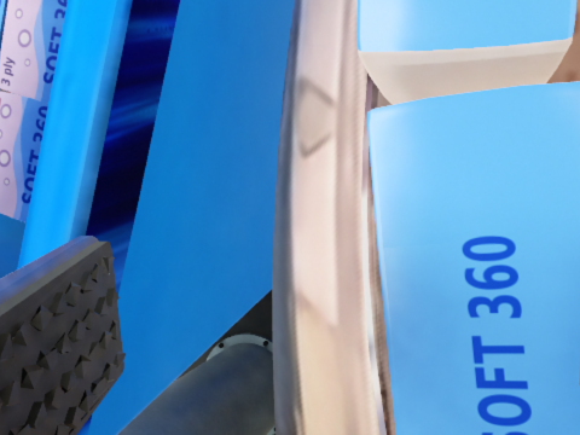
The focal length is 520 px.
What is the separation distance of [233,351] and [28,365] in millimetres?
967

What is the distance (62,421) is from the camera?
75mm

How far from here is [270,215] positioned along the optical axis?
0.488m

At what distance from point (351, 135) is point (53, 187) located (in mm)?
120

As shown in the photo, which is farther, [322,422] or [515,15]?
[322,422]

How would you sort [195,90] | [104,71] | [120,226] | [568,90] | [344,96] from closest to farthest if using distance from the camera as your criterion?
[568,90], [104,71], [120,226], [344,96], [195,90]

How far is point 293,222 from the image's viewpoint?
248 mm

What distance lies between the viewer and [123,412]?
0.308m

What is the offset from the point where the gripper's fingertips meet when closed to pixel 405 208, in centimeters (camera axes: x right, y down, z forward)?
(2.1, -1.8, 4.8)

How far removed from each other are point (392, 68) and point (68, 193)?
12.0cm

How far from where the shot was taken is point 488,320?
0.428ft

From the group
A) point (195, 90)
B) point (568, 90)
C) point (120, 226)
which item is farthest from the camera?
point (195, 90)

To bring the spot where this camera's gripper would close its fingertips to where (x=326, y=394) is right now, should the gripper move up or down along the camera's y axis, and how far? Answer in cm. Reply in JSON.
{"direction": "down", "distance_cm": 6.3}

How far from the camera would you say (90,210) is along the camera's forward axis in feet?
0.621

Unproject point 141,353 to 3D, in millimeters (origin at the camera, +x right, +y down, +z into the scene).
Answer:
(-87, 80, 309)

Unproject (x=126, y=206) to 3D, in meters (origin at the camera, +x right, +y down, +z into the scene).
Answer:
(-0.064, -0.005, 0.207)

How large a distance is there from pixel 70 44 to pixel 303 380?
0.170 meters

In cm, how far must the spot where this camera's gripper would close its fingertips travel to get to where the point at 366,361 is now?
14.4

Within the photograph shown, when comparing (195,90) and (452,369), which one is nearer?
(452,369)

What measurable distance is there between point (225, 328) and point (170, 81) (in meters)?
0.251

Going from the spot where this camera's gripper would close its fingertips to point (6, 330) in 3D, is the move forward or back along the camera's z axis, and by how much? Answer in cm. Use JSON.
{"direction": "back", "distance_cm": 2.7}

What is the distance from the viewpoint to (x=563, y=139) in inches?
4.93

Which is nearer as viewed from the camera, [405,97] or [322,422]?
[405,97]

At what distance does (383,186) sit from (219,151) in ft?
0.698

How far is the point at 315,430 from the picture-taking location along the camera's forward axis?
239 millimetres

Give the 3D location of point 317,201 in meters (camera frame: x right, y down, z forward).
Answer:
(0.012, -0.007, 0.237)

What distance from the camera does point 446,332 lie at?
13.4 cm
